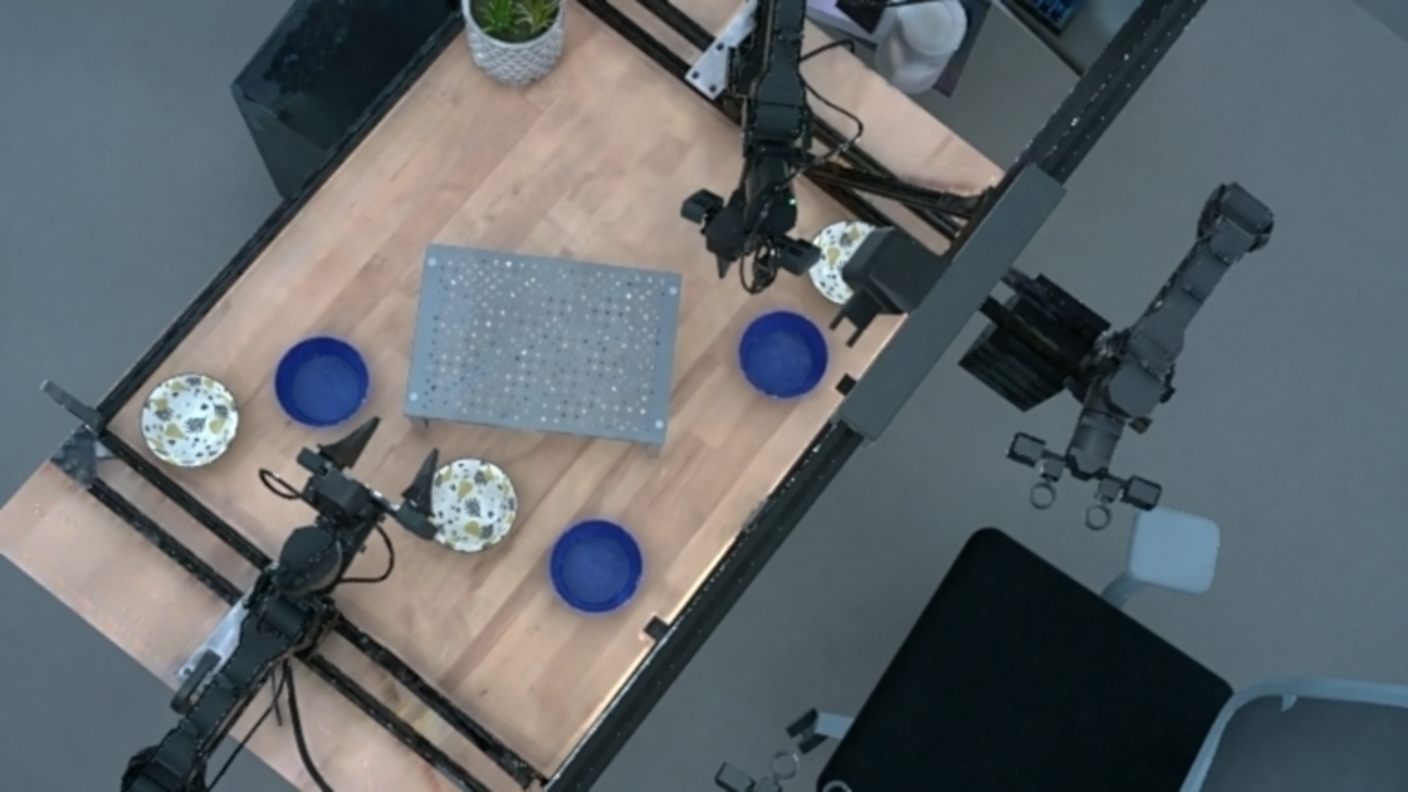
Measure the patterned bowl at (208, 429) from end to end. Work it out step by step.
True size ≈ 12.0 cm
Opposite edges: (144, 443), (234, 398)
Size in the image = sqrt((234 - 144)^2 + (443 - 398)^2) = 101 px
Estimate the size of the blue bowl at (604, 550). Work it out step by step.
True size ≈ 11.9 cm
Opposite edges: (596, 519), (596, 614)
Size in the image = 614 - 519 = 95 px
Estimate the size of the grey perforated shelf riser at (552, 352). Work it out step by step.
True size ≈ 31.7 cm
Opposite edges: (414, 336), (672, 366)
Size in the image = sqrt((672 - 414)^2 + (366 - 336)^2) = 260 px
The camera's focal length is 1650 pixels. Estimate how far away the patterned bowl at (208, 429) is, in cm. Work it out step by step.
Distance = focal length * true size / size in the image = 1650 * 12.0 / 101 = 196.0 cm
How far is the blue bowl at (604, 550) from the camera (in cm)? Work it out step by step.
Distance = focal length * true size / size in the image = 1650 * 11.9 / 95 = 206.7 cm
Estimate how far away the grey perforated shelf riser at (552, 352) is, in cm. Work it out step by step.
Distance = focal length * true size / size in the image = 1650 * 31.7 / 260 = 201.2 cm
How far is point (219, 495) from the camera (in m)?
2.090
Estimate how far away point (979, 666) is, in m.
2.479
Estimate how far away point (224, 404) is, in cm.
208.7
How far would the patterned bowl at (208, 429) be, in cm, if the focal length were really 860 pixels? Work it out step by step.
Distance = focal length * true size / size in the image = 860 * 12.0 / 101 = 102.2 cm
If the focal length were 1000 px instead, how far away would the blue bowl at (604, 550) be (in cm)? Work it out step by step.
Distance = focal length * true size / size in the image = 1000 * 11.9 / 95 = 125.3 cm
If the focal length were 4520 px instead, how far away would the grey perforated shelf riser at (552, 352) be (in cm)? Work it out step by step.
Distance = focal length * true size / size in the image = 4520 * 31.7 / 260 = 551.1 cm
